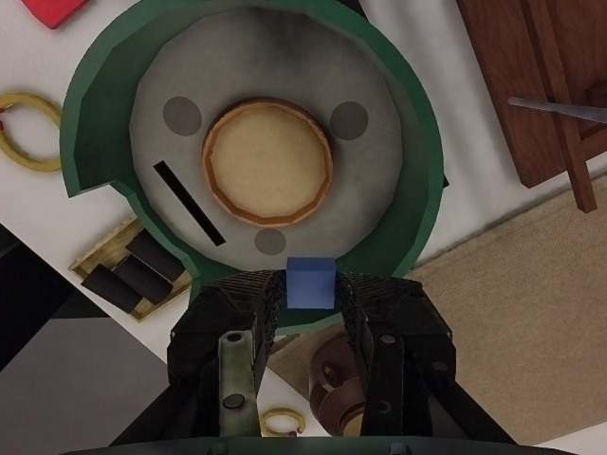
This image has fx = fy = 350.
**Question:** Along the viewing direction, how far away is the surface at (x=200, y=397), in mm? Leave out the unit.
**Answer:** 87

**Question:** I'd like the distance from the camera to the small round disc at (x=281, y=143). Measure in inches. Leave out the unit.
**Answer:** 7.9

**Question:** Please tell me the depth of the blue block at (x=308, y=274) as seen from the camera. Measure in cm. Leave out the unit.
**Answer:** 16.7

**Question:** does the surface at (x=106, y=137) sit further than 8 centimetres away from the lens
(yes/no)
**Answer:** yes

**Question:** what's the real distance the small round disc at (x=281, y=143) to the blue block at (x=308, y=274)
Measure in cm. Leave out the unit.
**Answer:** 8.1

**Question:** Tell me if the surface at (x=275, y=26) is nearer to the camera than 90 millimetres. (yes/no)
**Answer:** no

